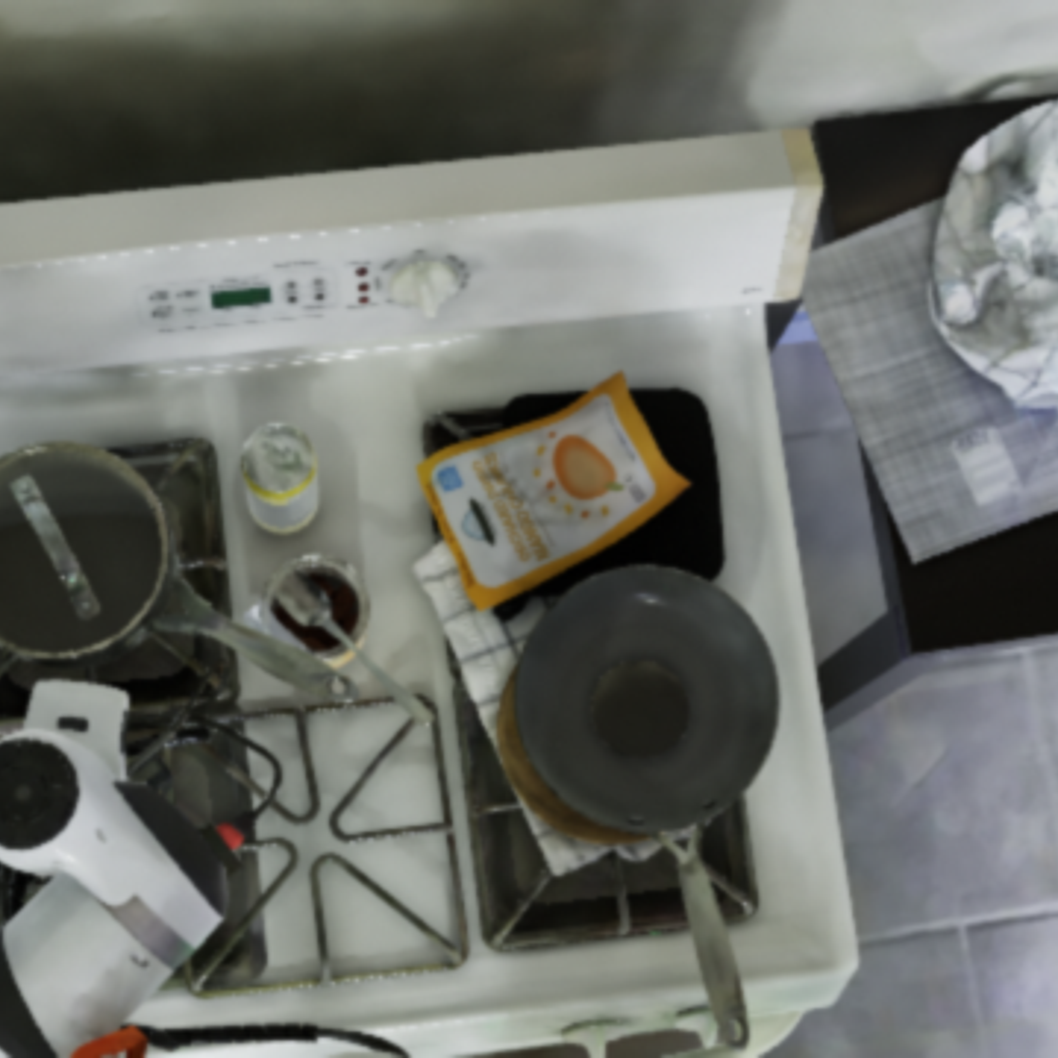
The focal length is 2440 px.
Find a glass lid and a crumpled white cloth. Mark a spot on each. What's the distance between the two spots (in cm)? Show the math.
Glass lid: pixel (45, 548), depth: about 179.1 cm
Crumpled white cloth: pixel (1024, 289), depth: about 218.4 cm
Offset across the image: about 83.3 cm
Depth offset = 218.4 - 179.1 = 39.3 cm
Total distance = sqrt(offset across the image^2 + depth offset^2) = sqrt(83.3^2 + 39.3^2) = 92.1 cm
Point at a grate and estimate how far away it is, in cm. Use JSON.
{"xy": [192, 983], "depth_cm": 187.8}
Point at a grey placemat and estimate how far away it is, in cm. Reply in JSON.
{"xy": [868, 321], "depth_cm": 221.2}
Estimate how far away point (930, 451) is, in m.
2.19
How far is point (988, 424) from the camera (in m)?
2.20
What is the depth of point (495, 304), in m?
1.85
